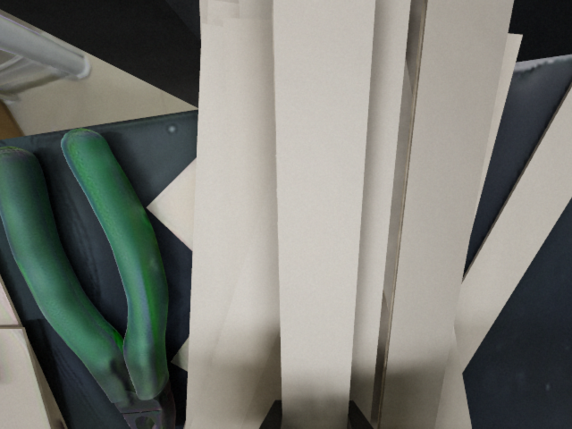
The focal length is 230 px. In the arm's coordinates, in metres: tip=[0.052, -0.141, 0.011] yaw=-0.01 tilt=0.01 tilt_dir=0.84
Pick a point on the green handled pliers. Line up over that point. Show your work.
Green handled pliers: pixel (125, 222)
Spot straight below the gripper: (313, 366)
Gap right in the picture ≈ -0.078 m
Gap up in the picture ≈ 0.080 m
Picture right, in the arm's axes = (cos(yaw), sin(yaw)) = (cos(-0.01), sin(-0.01)) = (1.000, -0.010)
Picture up, in the arm's axes = (-sin(yaw), cos(yaw)) = (0.010, 1.000)
Move = gap right × picture right + gap up × picture up = -0.078 × (1.000, -0.010) + 0.080 × (0.010, 1.000) = (-0.077, 0.081) m
Goal = tip + move = (0.052, -0.141) + (-0.077, 0.081) = (-0.025, -0.060) m
Length of the move = √((-0.077)² + 0.081²) = 0.112 m
Lined up before moving (within 0.02 m)? 0.112 ≥ 0.02, so no
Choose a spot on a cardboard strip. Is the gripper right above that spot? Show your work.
Cardboard strip: pixel (441, 211)
Spot straight below the gripper: (313, 366)
Gap right in the picture ≈ 0.046 m
Gap up in the picture ≈ 0.086 m
Picture right, in the arm's axes = (cos(yaw), sin(yaw)) = (cos(-0.01), sin(-0.01)) = (1.000, -0.010)
Picture up, in the arm's axes = (-sin(yaw), cos(yaw)) = (0.010, 1.000)
Move = gap right × picture right + gap up × picture up = 0.046 × (1.000, -0.010) + 0.086 × (0.010, 1.000) = (0.047, 0.086) m
Goal = tip + move = (0.052, -0.141) + (0.047, 0.086) = (0.099, -0.055) m
Length of the move = √(0.047² + 0.086²) = 0.098 m
Lined up (within 0.02 m)? 0.098 ≥ 0.02, so no
